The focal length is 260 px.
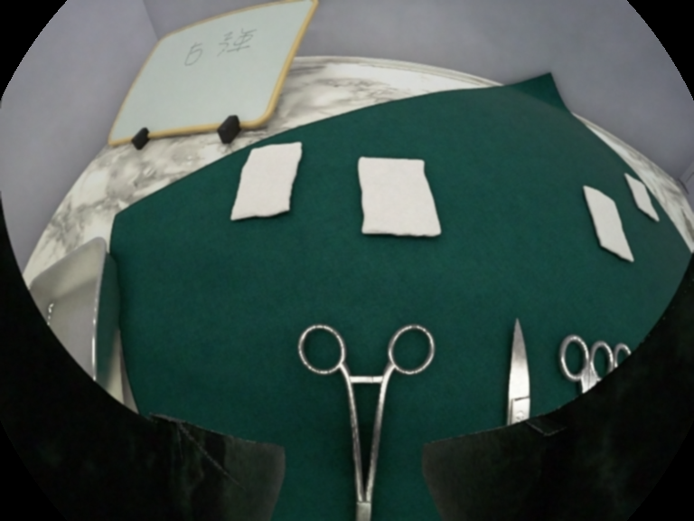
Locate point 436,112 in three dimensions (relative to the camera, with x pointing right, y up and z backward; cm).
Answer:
(9.3, 15.3, -23.3)

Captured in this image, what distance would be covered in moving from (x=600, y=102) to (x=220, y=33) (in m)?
0.61

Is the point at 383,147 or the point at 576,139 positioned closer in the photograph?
the point at 383,147

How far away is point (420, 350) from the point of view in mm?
125

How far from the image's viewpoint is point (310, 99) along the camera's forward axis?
0.26 metres

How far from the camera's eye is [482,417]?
0.344 ft

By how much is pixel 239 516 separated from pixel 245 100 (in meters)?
0.30

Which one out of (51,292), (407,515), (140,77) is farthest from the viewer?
(140,77)

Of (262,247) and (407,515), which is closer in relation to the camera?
(407,515)

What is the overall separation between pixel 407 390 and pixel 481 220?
12.1 cm

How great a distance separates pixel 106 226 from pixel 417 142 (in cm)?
30.9

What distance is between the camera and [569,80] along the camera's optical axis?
0.24 meters

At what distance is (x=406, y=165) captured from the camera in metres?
0.18

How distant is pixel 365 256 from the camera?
0.502 feet

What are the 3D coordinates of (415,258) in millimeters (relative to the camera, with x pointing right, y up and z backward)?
(40, 1, -151)

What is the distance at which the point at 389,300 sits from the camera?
5.50 inches

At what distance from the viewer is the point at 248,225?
16.7 centimetres

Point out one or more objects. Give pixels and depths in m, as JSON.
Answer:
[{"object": "whiteboard", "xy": [235, 48], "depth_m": 0.236}, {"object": "silver surgical instrument", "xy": [590, 380], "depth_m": 0.099}, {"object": "silver clamp", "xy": [367, 498], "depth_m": 0.084}, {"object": "white gauze", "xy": [407, 194], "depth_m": 0.168}]
